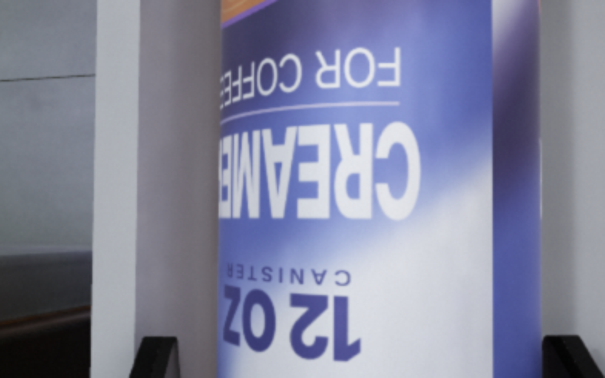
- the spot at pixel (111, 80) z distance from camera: 6.6 inches
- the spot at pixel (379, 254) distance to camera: 5.0 inches
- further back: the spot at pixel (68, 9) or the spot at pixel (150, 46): the spot at pixel (68, 9)
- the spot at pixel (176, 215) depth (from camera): 7.3 inches
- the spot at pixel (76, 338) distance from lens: 28.7 inches
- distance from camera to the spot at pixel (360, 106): 5.1 inches
